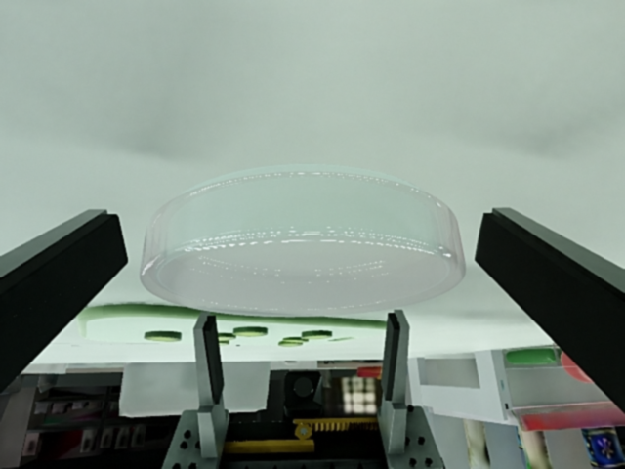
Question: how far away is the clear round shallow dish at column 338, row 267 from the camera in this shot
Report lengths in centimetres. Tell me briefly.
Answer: About 9.7 centimetres from the camera.

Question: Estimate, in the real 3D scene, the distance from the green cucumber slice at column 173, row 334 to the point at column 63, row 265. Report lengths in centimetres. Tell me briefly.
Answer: About 28.8 centimetres, straight-line.

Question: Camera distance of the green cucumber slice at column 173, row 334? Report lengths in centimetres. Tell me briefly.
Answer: 32.3 centimetres from the camera.

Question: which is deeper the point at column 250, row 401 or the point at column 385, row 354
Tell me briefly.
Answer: The point at column 250, row 401 lies farther out.

